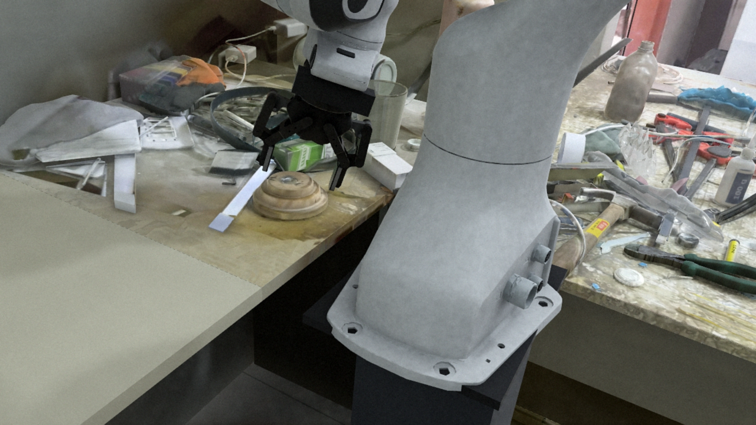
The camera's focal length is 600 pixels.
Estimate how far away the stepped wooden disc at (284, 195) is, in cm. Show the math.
Real size: about 9.6 cm
Edges: (252, 195), (327, 195)
Size in pixels = 327 - 252 = 75 px
Distance = focal length * real size / size in pixels = 600 * 9.6 / 75 = 76.8 cm
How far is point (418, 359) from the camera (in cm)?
44.8
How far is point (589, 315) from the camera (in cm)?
85.8
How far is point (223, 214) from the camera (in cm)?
72.5
